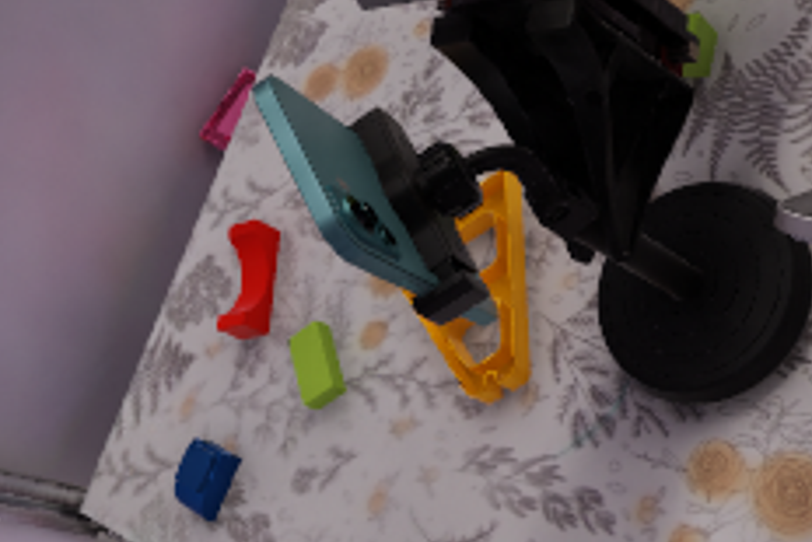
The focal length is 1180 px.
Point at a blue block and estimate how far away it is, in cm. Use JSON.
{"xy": [208, 477], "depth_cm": 75.5}
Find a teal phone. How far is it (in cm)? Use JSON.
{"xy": [355, 215], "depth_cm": 37.1}
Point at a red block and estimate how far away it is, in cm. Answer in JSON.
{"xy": [264, 250], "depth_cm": 79.4}
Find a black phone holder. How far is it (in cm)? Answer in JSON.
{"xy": [705, 274], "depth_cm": 57.5}
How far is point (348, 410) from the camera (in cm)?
72.6
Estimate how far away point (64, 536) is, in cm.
83.7
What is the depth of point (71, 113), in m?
0.809
